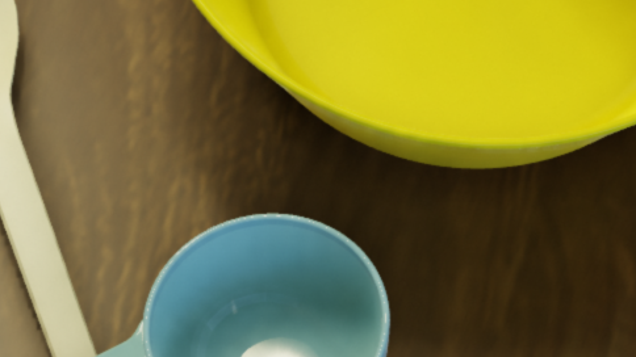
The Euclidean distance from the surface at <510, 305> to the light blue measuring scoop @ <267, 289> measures 0.2 ft.
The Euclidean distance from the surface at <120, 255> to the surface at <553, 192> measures 0.4 ft.
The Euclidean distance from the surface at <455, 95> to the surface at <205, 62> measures 0.2 ft.
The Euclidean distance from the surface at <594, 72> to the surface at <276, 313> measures 0.4 ft.
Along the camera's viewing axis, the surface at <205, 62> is 4.5 ft out.
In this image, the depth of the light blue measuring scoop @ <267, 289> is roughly 4.3 ft.
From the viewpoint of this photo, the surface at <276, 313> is 4.3 ft away.
